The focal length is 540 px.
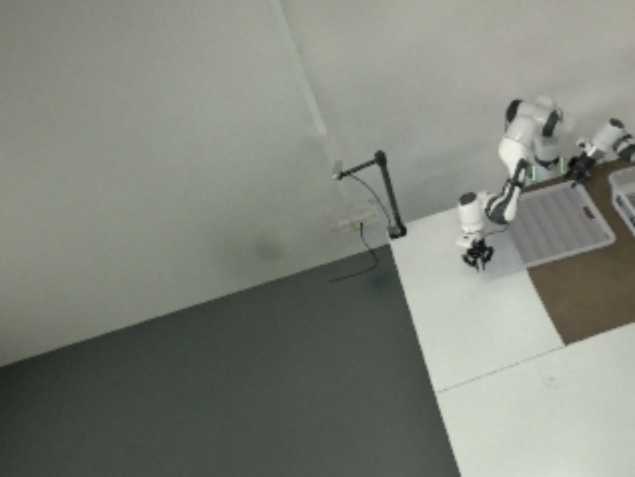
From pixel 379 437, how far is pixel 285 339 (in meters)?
0.792

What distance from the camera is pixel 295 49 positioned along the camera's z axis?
2325 mm

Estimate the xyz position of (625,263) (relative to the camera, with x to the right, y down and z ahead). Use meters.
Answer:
(1.209, 0.111, 1.929)

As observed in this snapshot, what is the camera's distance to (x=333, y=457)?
8.670 ft

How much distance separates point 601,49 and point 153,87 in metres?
2.144

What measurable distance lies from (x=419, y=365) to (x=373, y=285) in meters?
0.588

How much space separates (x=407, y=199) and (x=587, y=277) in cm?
131.5

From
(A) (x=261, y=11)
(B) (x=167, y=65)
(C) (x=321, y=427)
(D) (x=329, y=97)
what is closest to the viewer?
(A) (x=261, y=11)

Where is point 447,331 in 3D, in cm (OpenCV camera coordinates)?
(49.4, 35.4, 201.3)

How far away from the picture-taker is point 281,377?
3.002 m

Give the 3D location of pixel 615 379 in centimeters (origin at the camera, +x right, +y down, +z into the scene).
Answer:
(100.2, 48.8, 168.9)

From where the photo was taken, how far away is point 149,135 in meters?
2.604

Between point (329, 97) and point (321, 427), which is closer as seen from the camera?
point (329, 97)

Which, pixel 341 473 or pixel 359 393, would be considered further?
pixel 359 393

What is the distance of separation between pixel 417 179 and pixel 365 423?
1292mm

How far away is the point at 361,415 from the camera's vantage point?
2.720 meters

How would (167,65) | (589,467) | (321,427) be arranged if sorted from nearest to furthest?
(589,467) → (167,65) → (321,427)

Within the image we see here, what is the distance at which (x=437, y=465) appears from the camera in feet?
8.038

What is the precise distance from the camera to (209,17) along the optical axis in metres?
2.222

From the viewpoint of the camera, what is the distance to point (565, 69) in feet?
8.324

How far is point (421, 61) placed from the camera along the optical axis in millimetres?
2437

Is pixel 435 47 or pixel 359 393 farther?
pixel 359 393

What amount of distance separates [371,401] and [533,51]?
1921 mm
